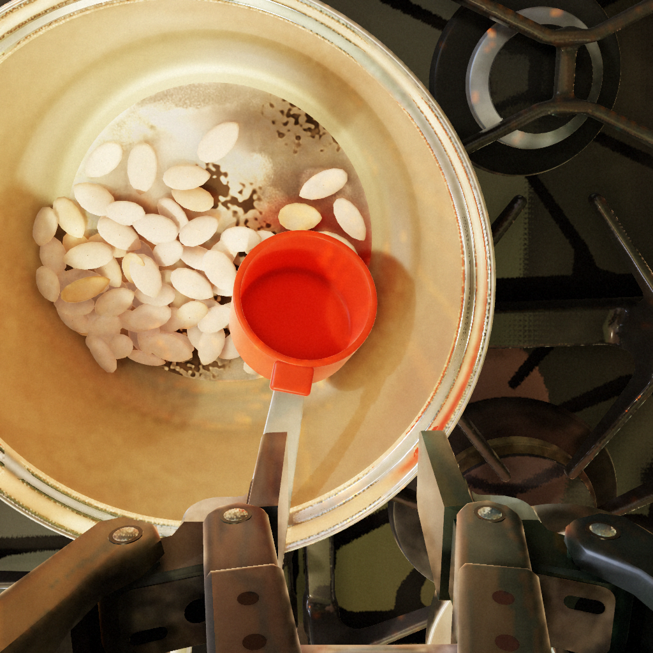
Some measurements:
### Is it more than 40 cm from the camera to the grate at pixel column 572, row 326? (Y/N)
N

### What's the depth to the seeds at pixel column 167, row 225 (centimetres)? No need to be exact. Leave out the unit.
28

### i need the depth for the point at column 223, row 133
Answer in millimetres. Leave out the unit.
271

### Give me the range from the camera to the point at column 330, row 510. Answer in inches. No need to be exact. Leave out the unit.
10

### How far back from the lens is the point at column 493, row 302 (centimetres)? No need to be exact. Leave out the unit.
21

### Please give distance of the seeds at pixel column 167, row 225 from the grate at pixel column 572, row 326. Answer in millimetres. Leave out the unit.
193

